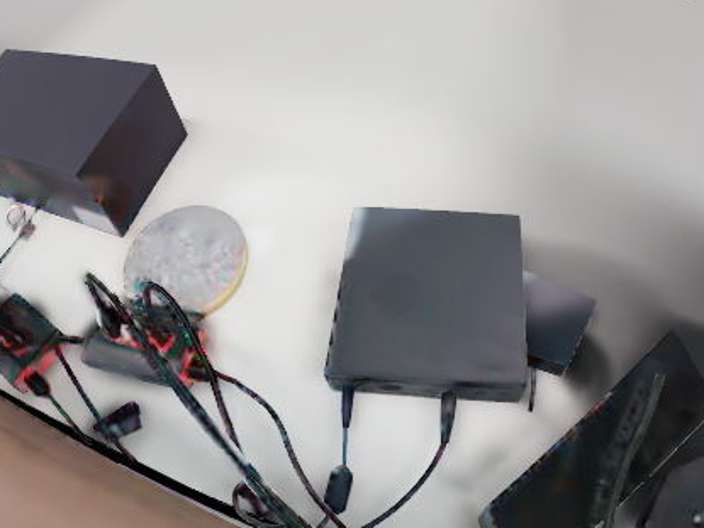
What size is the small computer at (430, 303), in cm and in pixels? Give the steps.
Real span ≈ 13.5 cm
Edges: (337, 298), (523, 309)
Span in pixels = √((523 - 337)² + (309 - 298)²) = 186 px
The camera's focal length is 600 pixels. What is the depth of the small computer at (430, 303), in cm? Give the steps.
Distance = focal length · real span / span in pixels = 600 · 13.5 / 186 = 43.5 cm
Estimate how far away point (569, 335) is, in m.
0.425
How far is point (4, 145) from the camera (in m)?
0.467
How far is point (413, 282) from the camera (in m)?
0.442
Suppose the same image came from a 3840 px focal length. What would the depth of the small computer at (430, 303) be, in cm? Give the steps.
Distance = focal length · real span / span in pixels = 3840 · 13.5 / 186 = 278.7 cm
